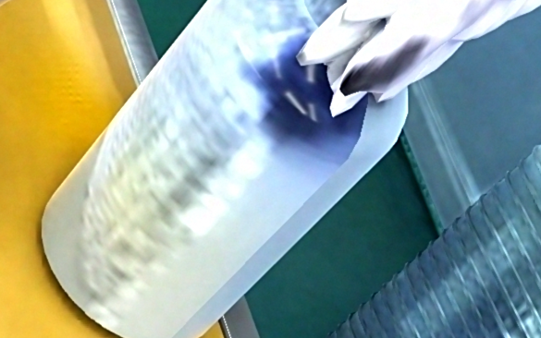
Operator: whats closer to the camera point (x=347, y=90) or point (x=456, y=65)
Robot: Measured from the camera, the closer of point (x=347, y=90) and point (x=456, y=65) is point (x=347, y=90).
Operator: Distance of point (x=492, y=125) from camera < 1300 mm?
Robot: No.
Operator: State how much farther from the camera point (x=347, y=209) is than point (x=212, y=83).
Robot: The depth of point (x=347, y=209) minus the depth of point (x=212, y=83) comes out to 1476 mm.
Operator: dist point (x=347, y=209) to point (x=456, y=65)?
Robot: The distance separating point (x=347, y=209) and point (x=456, y=65) is roughly 294 mm.
